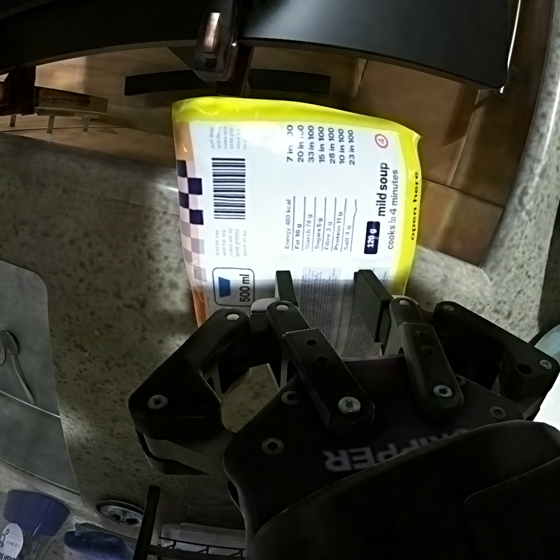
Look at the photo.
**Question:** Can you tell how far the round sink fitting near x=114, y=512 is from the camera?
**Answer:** The round sink fitting near x=114, y=512 has a depth from the camera of 34.4 cm.

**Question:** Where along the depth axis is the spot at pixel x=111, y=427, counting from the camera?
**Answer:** The spot at pixel x=111, y=427 sits 26.8 cm from the camera.

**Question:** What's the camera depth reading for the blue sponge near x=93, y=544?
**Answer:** The distance between the lens and the blue sponge near x=93, y=544 is 24.6 cm.

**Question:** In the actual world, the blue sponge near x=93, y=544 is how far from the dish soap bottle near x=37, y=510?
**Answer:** The vector from the blue sponge near x=93, y=544 to the dish soap bottle near x=37, y=510 has a length of 16.5 cm.

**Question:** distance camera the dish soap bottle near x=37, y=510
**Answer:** The distance from the camera to the dish soap bottle near x=37, y=510 is 30.8 cm.

